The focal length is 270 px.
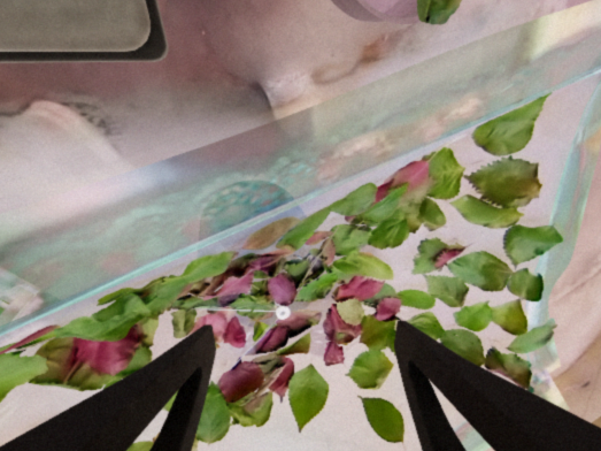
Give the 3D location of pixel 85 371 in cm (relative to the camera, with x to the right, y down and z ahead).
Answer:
(-24.1, 16.5, 32.3)

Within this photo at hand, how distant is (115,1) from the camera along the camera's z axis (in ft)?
1.074

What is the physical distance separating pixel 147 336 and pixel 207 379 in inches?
12.59

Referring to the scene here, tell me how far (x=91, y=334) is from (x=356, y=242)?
0.343 meters

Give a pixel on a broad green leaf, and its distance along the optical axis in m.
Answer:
(526, 237), 0.347 m

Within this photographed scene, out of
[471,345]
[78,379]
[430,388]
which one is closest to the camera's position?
[430,388]

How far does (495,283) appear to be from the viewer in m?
0.398

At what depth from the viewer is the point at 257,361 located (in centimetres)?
47.3

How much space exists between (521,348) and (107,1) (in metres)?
0.761

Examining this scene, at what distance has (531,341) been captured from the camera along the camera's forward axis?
42.2 centimetres

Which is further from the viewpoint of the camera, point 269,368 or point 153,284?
point 269,368

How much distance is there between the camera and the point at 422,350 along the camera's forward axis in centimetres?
8.5

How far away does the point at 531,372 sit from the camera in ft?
1.463

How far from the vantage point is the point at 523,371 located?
45.0cm

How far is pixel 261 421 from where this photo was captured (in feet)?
1.474

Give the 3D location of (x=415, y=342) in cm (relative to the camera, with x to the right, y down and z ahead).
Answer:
(3.9, 4.0, 8.9)

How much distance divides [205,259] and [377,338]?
1.209ft

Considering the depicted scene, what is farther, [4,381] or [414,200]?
[414,200]
